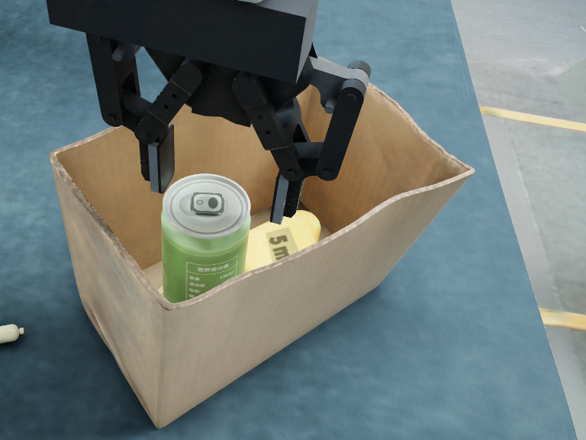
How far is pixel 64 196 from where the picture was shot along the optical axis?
0.40m

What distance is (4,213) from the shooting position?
54.9 cm

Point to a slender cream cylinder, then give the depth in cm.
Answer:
(10, 334), 46.1 cm

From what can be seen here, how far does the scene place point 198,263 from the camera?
383 mm

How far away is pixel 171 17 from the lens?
21.1 cm

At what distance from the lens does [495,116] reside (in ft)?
6.79

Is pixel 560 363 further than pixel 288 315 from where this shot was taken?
Yes

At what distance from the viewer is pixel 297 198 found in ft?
1.16

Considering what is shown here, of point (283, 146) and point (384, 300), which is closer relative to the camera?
point (283, 146)

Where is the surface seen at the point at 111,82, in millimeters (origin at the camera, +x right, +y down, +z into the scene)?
(-92, -70, 320)

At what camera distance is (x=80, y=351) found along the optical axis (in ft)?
1.54

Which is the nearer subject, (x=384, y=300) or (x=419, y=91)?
(x=384, y=300)

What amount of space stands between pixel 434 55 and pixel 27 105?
50.1 centimetres

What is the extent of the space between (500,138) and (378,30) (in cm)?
125.9

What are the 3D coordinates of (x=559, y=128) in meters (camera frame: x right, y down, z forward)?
(0.873, -0.298, 2.074)

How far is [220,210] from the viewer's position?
384 mm

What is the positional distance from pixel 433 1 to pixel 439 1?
0.01 meters

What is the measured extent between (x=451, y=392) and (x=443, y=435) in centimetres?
3.7
